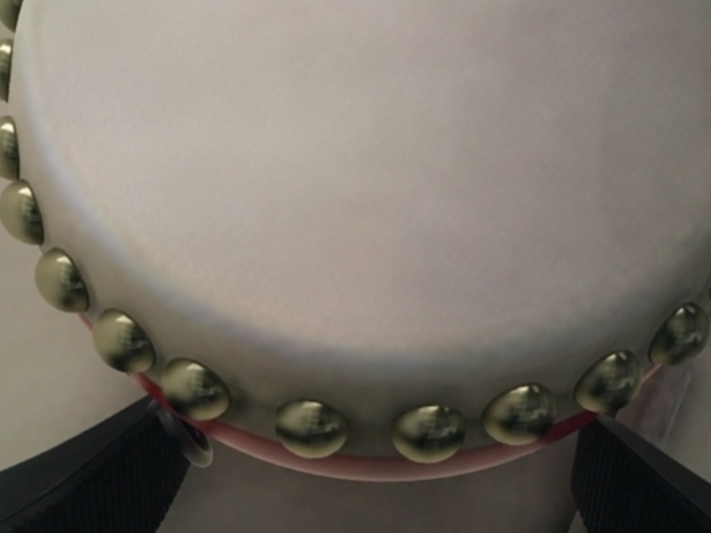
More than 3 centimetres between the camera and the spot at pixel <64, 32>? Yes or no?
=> yes
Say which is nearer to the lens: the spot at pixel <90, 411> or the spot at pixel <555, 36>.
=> the spot at pixel <555, 36>
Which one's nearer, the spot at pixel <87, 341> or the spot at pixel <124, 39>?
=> the spot at pixel <124, 39>
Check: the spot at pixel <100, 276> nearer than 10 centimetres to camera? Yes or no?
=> yes
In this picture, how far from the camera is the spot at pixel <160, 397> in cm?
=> 7.4 centimetres
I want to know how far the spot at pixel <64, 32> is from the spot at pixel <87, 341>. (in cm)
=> 12.5 centimetres
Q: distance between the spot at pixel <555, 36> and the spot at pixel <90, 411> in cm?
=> 16.6 centimetres
